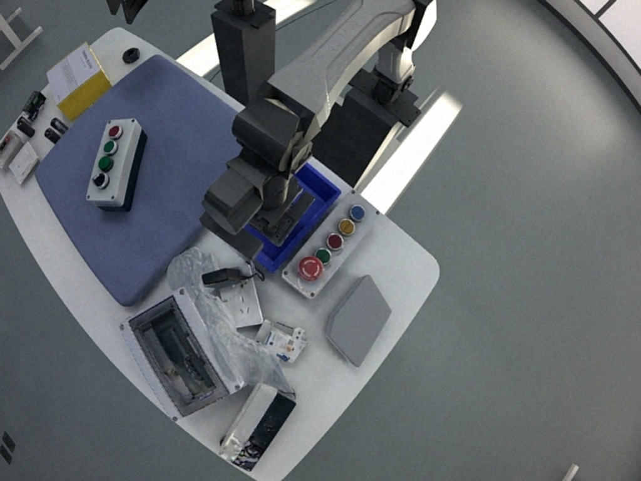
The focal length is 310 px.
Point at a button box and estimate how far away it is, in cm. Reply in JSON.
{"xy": [299, 272], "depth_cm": 49.1}
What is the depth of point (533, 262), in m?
1.48
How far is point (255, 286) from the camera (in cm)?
56.3
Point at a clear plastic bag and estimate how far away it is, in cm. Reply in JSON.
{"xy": [249, 356], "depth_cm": 45.9}
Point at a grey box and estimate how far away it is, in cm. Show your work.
Location: (354, 328)
Edges: (337, 349), (381, 293)
Size in the image = sqrt((381 - 337)^2 + (349 - 293)^2) = 71 px
True size: about 12.5 cm
Distance from the camera = focal length * true size / size in the image = 310 * 12.5 / 71 = 54.6 cm
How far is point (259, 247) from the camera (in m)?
0.39
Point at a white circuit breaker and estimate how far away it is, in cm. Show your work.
Location: (279, 339)
Edges: (262, 323), (300, 352)
Size in the image = sqrt((300 - 262)^2 + (352 - 323)^2) = 48 px
True size: about 8.2 cm
Distance from the camera = focal length * true size / size in the image = 310 * 8.2 / 48 = 53.0 cm
